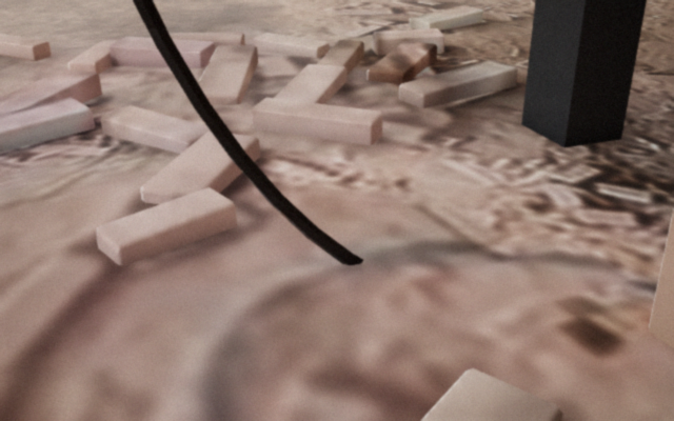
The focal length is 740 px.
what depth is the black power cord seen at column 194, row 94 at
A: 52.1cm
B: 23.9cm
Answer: B
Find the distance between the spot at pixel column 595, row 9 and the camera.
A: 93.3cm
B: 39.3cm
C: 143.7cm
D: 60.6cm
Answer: B
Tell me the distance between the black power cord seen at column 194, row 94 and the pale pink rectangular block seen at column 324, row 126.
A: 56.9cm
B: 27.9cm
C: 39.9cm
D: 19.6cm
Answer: D
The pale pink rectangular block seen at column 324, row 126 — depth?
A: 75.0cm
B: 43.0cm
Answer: B
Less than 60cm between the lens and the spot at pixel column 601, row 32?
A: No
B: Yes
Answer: B
